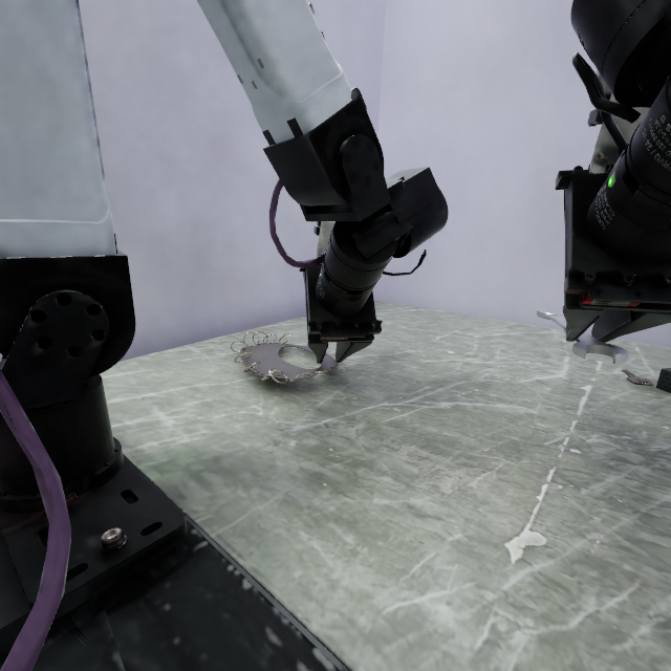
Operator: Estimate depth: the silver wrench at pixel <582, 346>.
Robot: 27.4 cm.
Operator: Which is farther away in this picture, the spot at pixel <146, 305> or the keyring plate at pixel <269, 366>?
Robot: The spot at pixel <146, 305>.
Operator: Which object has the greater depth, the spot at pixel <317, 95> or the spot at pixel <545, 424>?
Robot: The spot at pixel <545, 424>.
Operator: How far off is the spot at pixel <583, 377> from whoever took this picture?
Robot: 47.8 cm.
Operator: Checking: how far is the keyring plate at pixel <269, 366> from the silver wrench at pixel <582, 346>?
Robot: 31.7 cm.
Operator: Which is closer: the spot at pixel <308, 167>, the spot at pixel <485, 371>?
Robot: The spot at pixel <308, 167>.
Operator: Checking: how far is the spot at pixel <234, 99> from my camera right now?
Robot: 59.0 cm.
